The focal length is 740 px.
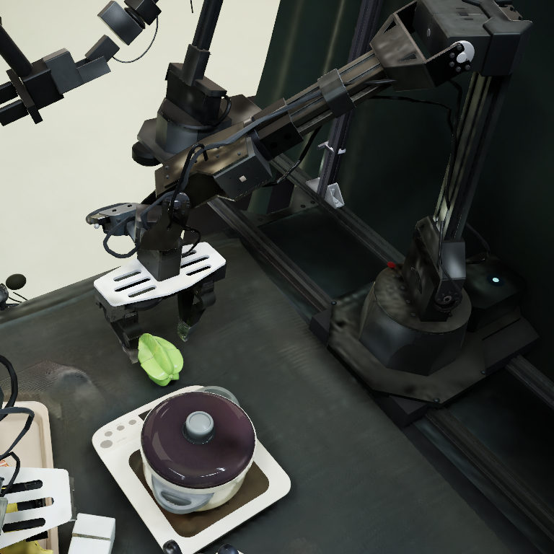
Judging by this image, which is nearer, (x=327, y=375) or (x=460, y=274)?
(x=460, y=274)

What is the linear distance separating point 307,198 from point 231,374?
40.7 cm

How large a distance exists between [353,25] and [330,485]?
2.198ft

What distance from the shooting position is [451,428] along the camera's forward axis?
0.90m

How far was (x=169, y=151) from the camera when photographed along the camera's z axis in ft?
3.98

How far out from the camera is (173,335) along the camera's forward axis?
0.96 meters

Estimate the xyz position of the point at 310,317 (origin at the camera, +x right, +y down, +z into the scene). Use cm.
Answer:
(4.6, 5.6, 102.6)

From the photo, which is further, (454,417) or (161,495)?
(454,417)

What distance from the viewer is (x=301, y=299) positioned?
3.443 feet

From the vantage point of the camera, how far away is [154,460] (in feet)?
2.31

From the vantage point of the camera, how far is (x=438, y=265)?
846 millimetres

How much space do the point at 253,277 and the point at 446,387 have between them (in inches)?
12.49

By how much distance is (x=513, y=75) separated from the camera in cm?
93.5

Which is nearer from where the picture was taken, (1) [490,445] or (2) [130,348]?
(2) [130,348]

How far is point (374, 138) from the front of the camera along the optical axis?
110.4 centimetres

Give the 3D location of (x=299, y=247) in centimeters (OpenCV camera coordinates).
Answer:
(3.5, -4.6, 113.5)

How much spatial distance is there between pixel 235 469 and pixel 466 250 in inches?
21.22
